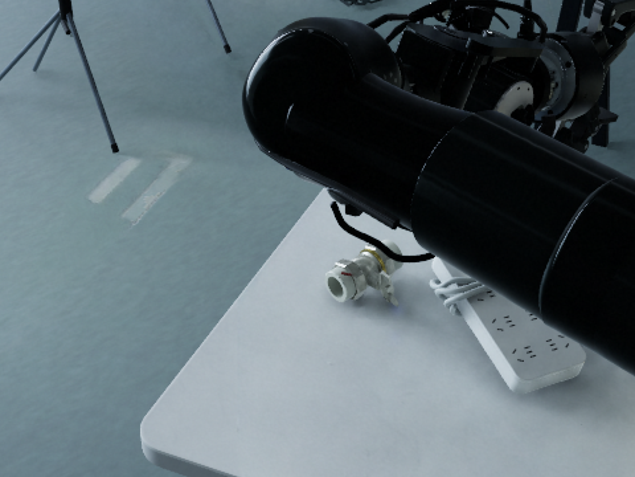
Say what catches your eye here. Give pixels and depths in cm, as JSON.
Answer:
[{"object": "silver metal pipe fitting", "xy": [359, 268], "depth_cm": 149.9}]

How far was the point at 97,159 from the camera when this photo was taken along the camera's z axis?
309.8 centimetres

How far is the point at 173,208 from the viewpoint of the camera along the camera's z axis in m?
2.94

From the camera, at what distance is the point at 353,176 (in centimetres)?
81.2

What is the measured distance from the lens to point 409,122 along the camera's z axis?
792 mm

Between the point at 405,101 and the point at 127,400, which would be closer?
the point at 405,101

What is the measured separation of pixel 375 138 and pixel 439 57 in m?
0.18

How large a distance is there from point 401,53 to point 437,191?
0.24 m

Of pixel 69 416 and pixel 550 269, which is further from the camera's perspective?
pixel 69 416

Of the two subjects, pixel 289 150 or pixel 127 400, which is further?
pixel 127 400

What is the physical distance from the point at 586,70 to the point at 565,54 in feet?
0.07

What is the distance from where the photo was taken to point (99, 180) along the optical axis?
9.944 feet

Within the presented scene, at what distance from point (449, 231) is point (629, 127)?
2.49 metres

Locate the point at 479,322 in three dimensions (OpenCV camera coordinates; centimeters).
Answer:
(16.5, 8.5, 141.7)

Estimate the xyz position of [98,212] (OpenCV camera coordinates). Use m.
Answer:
(-0.464, -0.055, 2.936)

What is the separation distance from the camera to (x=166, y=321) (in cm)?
264.9

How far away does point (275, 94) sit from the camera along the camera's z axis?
842 millimetres

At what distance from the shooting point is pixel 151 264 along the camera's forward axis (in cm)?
279.0
